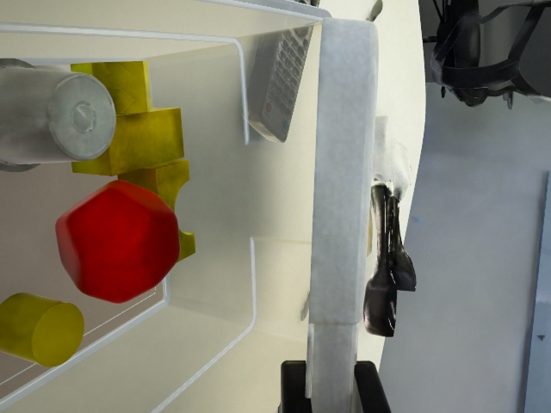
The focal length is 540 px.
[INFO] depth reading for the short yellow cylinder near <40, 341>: 0.235 m.
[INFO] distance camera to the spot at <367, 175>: 0.120 m.
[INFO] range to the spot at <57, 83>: 0.212 m.
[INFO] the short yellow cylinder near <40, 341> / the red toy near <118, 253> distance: 0.050 m.
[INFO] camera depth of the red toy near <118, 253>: 0.244 m.
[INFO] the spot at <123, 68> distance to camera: 0.260 m.
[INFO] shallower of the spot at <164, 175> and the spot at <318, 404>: The spot at <318, 404>.
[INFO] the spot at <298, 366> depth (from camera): 0.146 m.
